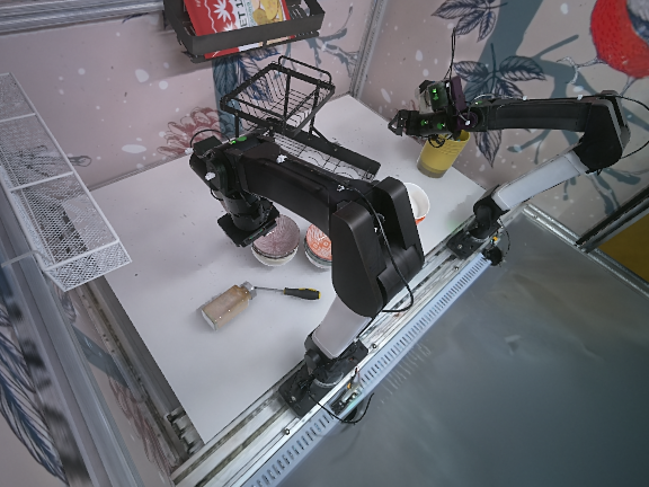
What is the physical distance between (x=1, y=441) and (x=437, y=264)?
2.914 ft

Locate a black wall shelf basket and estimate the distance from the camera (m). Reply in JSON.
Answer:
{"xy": [307, 24], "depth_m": 0.841}

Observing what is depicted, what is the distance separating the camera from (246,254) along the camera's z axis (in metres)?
0.814

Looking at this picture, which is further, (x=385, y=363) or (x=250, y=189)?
(x=385, y=363)

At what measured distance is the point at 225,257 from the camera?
79.7 cm

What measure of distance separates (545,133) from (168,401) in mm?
1228

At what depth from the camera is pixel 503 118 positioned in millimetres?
743

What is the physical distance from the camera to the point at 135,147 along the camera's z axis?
2.938 ft

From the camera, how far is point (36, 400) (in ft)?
0.845

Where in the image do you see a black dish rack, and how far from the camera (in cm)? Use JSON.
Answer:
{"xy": [372, 168], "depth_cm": 103.7}

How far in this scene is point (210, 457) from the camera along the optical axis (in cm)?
55.7

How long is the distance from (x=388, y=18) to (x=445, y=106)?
0.596 m

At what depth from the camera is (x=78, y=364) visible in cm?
27.3

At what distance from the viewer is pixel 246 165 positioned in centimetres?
40.3

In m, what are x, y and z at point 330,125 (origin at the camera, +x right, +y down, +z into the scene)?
(0.020, -0.439, 1.210)

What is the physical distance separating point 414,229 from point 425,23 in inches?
40.94

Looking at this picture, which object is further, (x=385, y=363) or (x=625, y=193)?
(x=625, y=193)

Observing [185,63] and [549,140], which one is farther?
[549,140]

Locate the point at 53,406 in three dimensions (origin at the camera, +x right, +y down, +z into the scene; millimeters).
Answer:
(-222, 133, 252)

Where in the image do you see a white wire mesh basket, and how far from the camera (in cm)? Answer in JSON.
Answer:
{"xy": [42, 263], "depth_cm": 32.7}
